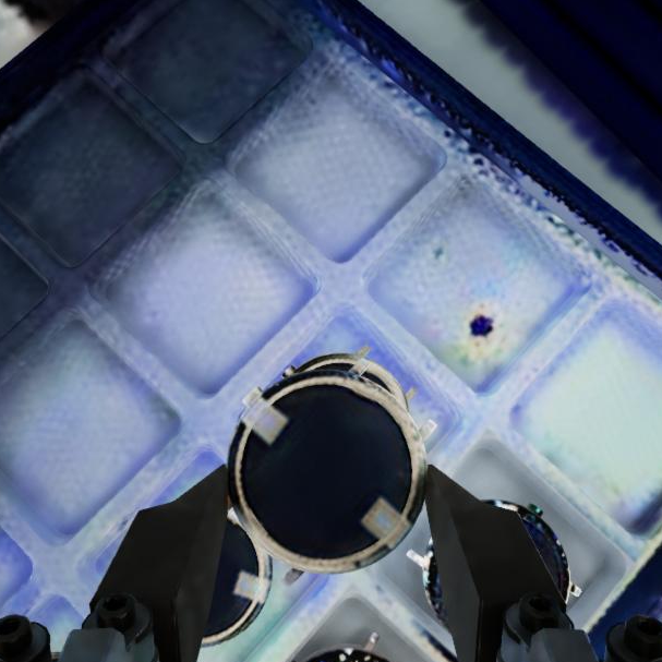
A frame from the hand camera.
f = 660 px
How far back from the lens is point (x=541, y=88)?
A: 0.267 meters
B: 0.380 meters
A

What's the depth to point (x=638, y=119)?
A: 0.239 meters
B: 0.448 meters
A

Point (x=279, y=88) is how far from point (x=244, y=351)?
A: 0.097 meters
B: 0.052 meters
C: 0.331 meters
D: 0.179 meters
A

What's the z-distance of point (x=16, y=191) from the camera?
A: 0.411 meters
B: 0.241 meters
B

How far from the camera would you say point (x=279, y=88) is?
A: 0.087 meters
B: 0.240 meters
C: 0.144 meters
B

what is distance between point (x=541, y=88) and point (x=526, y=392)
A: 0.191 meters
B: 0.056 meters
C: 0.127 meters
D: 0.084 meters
C

